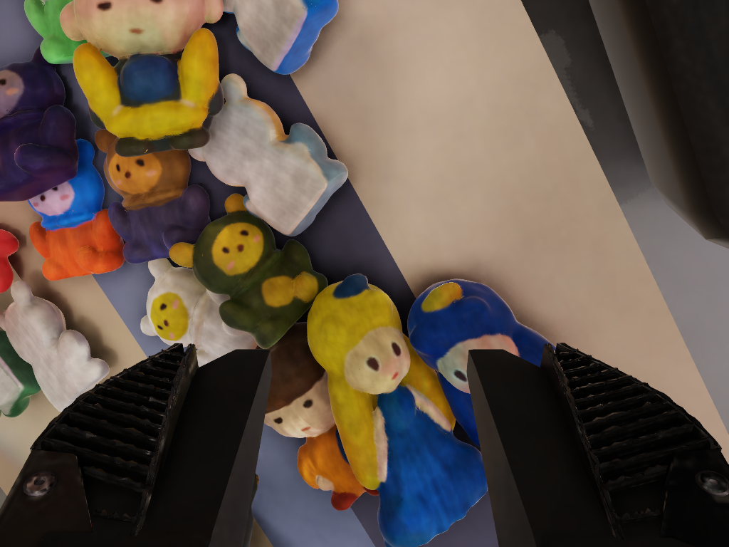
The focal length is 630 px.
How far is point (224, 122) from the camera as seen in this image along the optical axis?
0.221 m

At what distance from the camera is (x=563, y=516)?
0.104 metres

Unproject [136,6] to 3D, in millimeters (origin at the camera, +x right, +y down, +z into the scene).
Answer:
(-70, -82, 192)

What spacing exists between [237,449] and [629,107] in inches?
18.04

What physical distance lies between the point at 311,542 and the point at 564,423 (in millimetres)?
202

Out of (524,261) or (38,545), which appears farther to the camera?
(524,261)

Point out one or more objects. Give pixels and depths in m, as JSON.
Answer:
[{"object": "bear figurine", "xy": [253, 133], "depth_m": 0.217}, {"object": "yellow haired figurine", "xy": [398, 408], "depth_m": 0.227}]

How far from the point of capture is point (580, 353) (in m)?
0.145

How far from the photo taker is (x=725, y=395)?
2.192 ft

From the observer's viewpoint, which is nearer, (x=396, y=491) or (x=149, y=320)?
(x=396, y=491)

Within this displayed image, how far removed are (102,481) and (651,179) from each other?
0.498m

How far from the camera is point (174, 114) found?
0.666 feet

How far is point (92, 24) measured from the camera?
19.6 centimetres

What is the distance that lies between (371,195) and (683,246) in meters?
0.505

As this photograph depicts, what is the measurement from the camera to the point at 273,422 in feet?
0.809

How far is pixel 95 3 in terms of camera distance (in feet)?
0.635

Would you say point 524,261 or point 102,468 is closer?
point 102,468

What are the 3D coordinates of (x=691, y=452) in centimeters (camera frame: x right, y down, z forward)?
(6.0, 3.3, 11.5)
